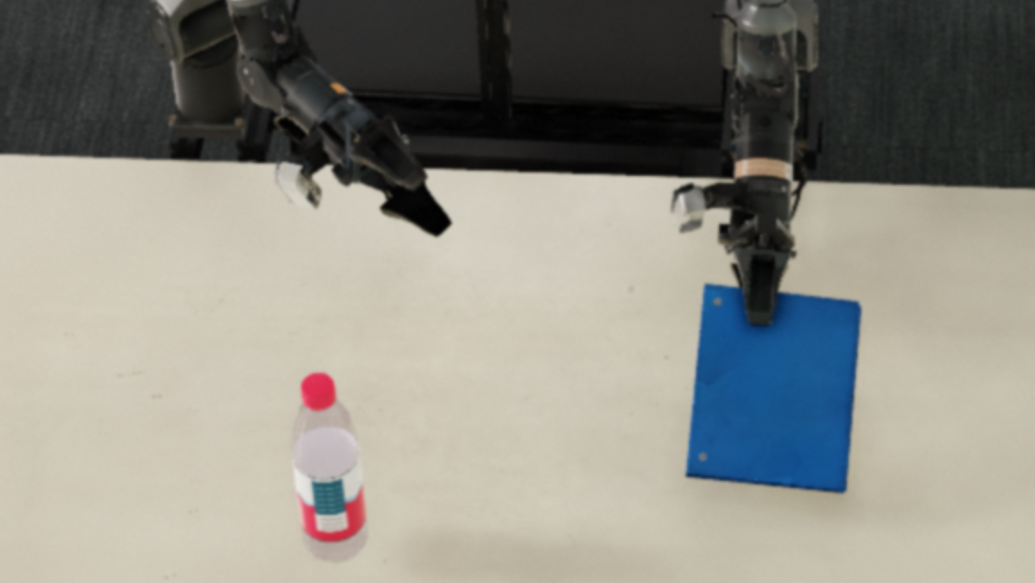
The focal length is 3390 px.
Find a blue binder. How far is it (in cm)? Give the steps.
Location: (766, 397)
Opposite edges: (765, 486), (784, 292)
Size in pixels = sqrt((784 - 765)^2 + (486 - 292)^2) = 195 px
Physical size ≈ 19.0 cm
Distance from the camera = focal length * physical size / size in pixels = 3390 * 19.0 / 195 = 330.3 cm
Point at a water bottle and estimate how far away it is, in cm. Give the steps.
Location: (323, 533)
Opposite edges: (296, 483), (361, 476)
Size in pixels = sqrt((361 - 296)^2 + (483 - 476)^2) = 65 px
Physical size ≈ 6.1 cm
Distance from the camera = focal length * physical size / size in pixels = 3390 * 6.1 / 65 = 318.1 cm
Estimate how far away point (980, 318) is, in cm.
343.7
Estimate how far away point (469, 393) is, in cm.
336.7
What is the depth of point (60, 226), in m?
3.527
